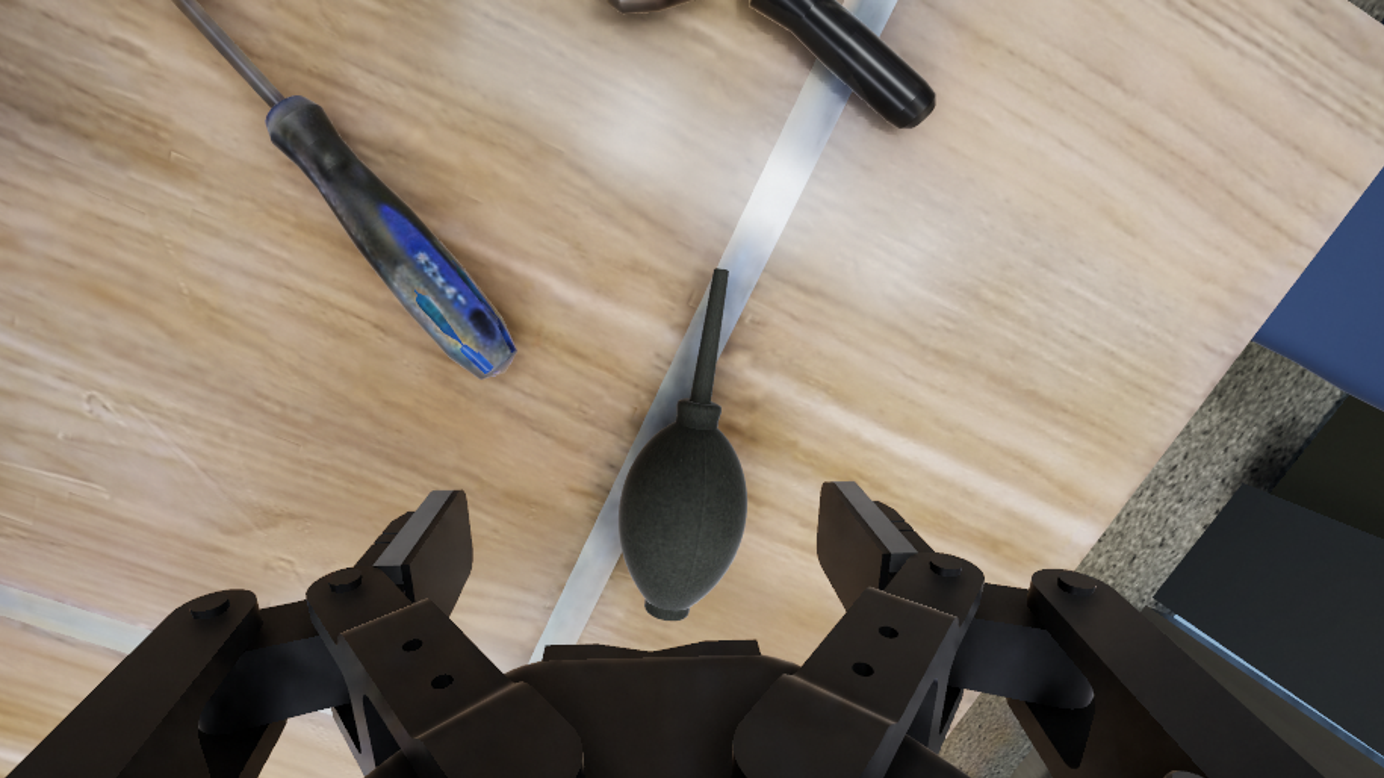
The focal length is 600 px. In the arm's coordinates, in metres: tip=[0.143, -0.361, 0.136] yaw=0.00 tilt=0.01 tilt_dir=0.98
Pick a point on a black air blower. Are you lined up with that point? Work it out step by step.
Black air blower: pixel (692, 554)
Where the gripper would land: (639, 393)
Error right in the image ≈ 0.018 m
Error up in the image ≈ -0.051 m
Image right, in the arm's axes = (cos(yaw), sin(yaw)) = (cos(0.00), sin(0.00)) = (1.000, 0.000)
Image up, in the arm's axes = (-sin(yaw), cos(yaw)) = (0.000, 1.000)
Move = error right × image right + error up × image up = 0.018 × (1.000, 0.000) + (-0.051) × (0.000, 1.000) = (0.018, -0.051) m
Goal = tip + move = (0.143, -0.361) + (0.018, -0.051) = (0.161, -0.412) m
Distance to move = √(0.018² + (-0.051)²) = 0.054 m
Lined up (within 0.02 m)? 0.054 ≥ 0.02, so no
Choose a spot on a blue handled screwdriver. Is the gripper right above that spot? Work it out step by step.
Blue handled screwdriver: pixel (316, 143)
Where the gripper would land: (639, 393)
Error right in the image ≈ -0.114 m
Error up in the image ≈ 0.099 m
Image right, in the arm's axes = (cos(yaw), sin(yaw)) = (cos(0.00), sin(0.00)) = (1.000, 0.000)
Image up, in the arm's axes = (-sin(yaw), cos(yaw)) = (0.000, 1.000)
Move = error right × image right + error up × image up = -0.114 × (1.000, 0.000) + 0.099 × (0.000, 1.000) = (-0.114, 0.099) m
Goal = tip + move = (0.143, -0.361) + (-0.114, 0.099) = (0.029, -0.262) m
Distance to move = √((-0.114)² + 0.099²) = 0.151 m
Lined up (within 0.02 m)? 0.151 ≥ 0.02, so no
